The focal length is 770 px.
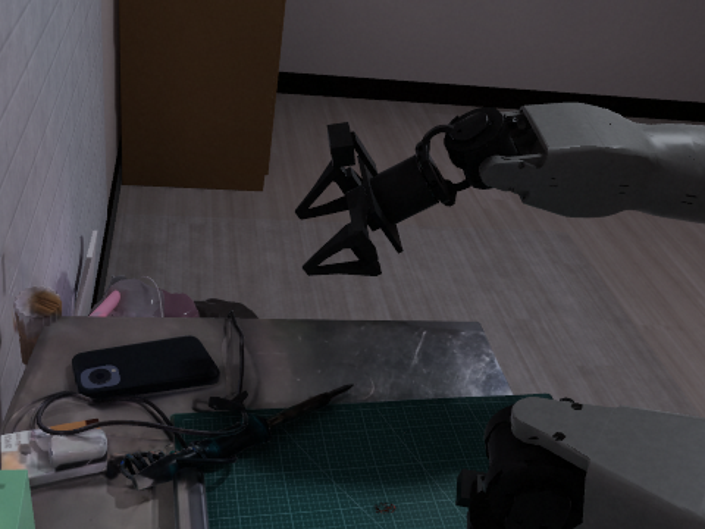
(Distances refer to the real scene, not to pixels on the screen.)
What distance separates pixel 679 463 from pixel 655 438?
2.1cm

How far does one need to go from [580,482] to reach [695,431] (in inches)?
2.81

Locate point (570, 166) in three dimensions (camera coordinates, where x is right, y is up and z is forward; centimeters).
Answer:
(21.5, 9.7, 77.9)

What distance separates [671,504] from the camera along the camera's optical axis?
0.41m

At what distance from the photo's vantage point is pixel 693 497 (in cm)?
41.7

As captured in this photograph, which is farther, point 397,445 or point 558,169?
point 397,445

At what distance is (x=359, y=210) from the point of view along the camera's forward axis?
2.617ft

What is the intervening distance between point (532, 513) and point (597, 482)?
5.5cm

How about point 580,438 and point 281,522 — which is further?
point 281,522

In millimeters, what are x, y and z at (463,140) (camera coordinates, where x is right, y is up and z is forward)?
(110, 123, 777)

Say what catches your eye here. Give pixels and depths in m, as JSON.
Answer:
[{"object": "white charger block", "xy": [80, 453], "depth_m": 0.759}, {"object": "black phone", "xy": [153, 375], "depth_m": 0.899}]

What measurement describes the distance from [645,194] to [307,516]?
0.48 meters

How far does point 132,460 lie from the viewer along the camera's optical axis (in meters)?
0.77

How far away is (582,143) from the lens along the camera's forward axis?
0.77 meters

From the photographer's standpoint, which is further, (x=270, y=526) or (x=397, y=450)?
(x=397, y=450)

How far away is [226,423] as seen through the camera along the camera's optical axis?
864 mm

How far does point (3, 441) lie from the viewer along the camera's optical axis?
30.59 inches

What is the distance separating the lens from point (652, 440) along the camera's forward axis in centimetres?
45.5
